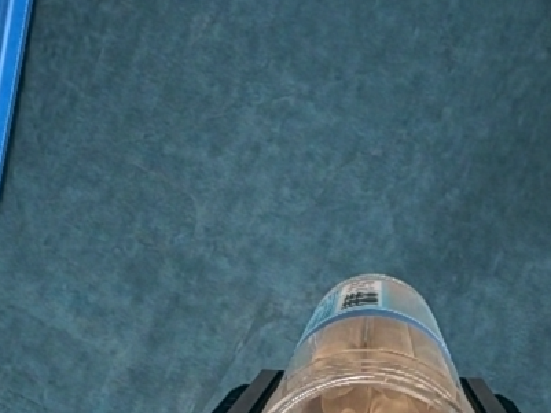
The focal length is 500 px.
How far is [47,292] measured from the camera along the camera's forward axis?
371 mm

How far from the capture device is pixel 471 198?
1.010 ft

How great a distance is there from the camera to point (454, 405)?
0.089 meters

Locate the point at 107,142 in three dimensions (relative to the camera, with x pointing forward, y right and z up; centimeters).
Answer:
(35.6, -10.6, 4.0)

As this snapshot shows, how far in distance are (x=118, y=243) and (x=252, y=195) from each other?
98 millimetres

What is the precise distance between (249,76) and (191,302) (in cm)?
15.5

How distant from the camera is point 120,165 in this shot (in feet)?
1.164

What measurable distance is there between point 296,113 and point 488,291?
171 mm

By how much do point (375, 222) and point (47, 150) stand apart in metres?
0.222

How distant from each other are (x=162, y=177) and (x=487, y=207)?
0.213 m

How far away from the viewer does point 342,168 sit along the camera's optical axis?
0.324 m

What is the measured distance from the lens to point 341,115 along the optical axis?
0.323m

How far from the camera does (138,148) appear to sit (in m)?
0.352

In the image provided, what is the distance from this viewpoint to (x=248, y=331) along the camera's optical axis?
343mm

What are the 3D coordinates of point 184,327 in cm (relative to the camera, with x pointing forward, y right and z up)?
(35.2, -6.1, -8.5)

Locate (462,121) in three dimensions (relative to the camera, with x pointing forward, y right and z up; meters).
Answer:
(0.307, 0.118, 0.054)

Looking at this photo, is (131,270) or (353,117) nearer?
(353,117)

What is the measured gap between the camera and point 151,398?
1.181ft

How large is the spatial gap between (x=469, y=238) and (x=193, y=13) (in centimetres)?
22.5
